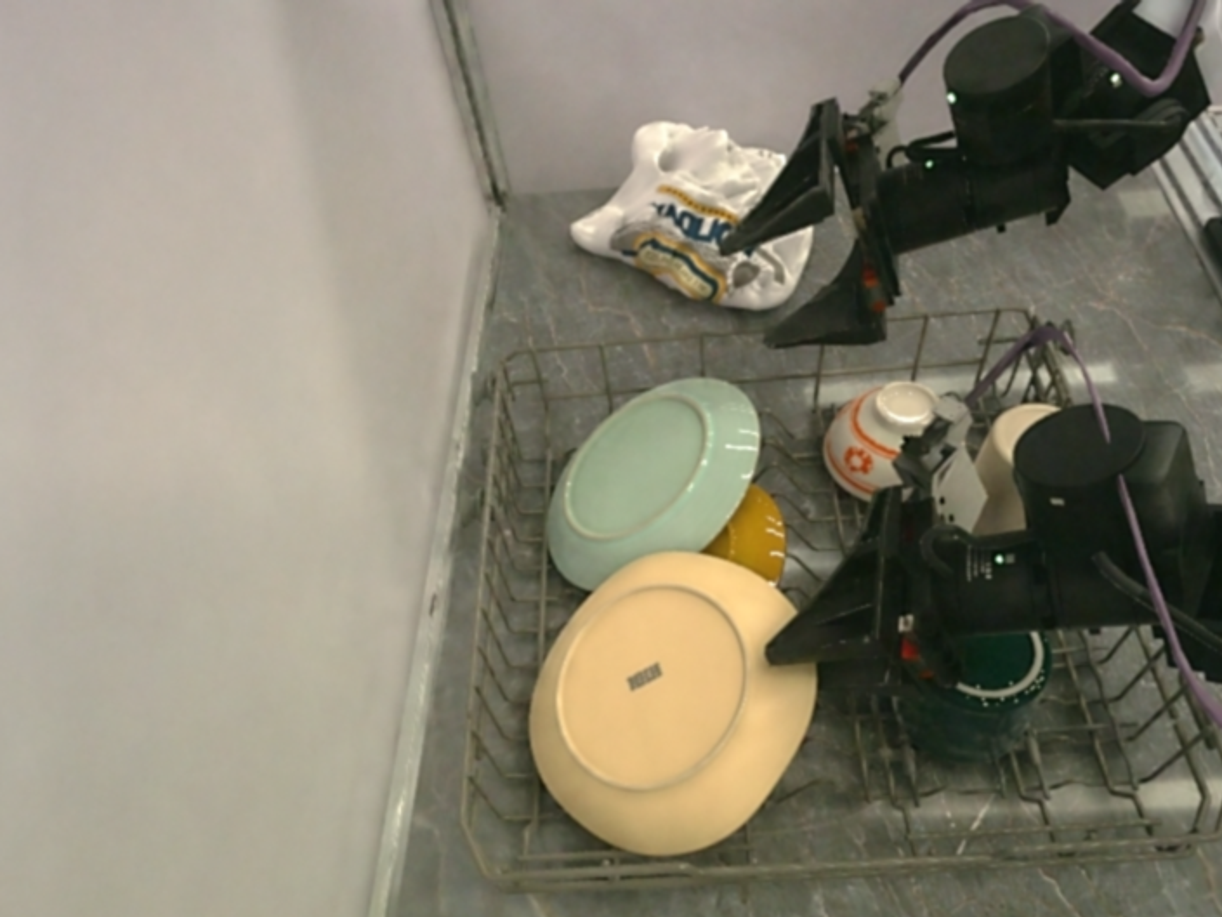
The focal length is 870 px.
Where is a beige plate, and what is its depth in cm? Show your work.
Pixel: (670, 721)
Opposite edges: (588, 828), (757, 575)
Apparent size = √((757 − 588)² + (828 − 575)²) = 304 px
Real size ≈ 19.5 cm
Distance from the camera = focal length × real size ÷ apparent size = 870 × 19.5 ÷ 304 = 55.8 cm
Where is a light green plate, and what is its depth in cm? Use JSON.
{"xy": [637, 504], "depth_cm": 64.8}
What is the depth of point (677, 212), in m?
0.826
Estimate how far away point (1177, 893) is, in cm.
54.2
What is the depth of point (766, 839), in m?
0.581
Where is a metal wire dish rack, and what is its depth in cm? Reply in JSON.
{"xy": [497, 462], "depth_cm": 67.6}
